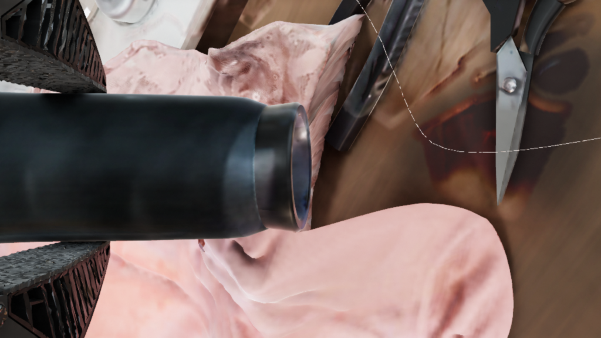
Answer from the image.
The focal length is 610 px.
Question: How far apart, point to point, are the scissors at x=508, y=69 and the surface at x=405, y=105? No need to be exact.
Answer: ~3 inches

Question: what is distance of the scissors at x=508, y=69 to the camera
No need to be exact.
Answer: ~14 inches

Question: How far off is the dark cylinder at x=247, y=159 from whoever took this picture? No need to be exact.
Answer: ~6 inches

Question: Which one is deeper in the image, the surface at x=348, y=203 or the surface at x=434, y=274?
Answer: the surface at x=348, y=203

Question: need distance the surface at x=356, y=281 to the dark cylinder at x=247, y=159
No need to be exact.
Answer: ~8 inches

